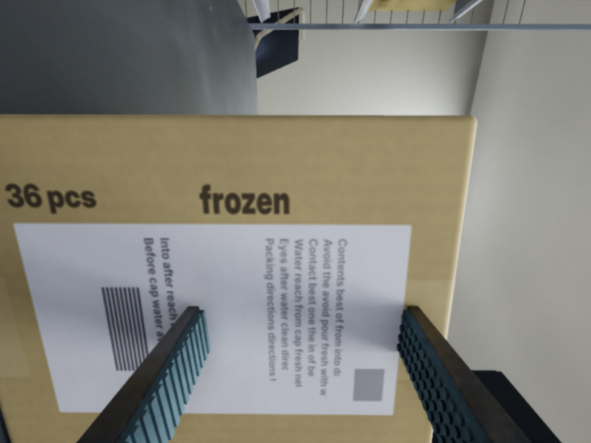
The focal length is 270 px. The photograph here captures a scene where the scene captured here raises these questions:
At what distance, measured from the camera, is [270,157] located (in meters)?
0.11

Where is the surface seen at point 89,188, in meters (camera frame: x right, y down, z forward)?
(-0.082, -0.012, 0.114)

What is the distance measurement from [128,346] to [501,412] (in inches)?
5.65

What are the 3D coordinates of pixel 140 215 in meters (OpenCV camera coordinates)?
(-0.063, -0.001, 0.115)

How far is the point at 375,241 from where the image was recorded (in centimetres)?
11.3

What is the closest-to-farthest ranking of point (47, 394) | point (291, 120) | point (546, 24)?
1. point (291, 120)
2. point (47, 394)
3. point (546, 24)

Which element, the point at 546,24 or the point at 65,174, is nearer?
the point at 65,174

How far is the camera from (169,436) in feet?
0.27

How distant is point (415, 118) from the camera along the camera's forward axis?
0.347ft

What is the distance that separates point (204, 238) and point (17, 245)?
0.08 metres

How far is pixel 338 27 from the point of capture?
3.203 feet

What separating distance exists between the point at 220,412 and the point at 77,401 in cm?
7.0

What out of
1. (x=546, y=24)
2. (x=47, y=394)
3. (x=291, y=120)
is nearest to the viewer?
(x=291, y=120)

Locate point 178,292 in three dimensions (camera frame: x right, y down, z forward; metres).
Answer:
(-0.050, 0.032, 0.119)

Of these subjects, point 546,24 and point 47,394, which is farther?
point 546,24

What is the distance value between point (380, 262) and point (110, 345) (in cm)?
12.8

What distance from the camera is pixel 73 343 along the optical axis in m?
0.12

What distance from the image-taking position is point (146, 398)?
0.246ft

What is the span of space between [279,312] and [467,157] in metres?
0.10

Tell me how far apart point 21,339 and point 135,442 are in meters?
0.10

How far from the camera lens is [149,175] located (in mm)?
112

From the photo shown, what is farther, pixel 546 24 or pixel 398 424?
pixel 546 24

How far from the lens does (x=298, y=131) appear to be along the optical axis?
10.8cm
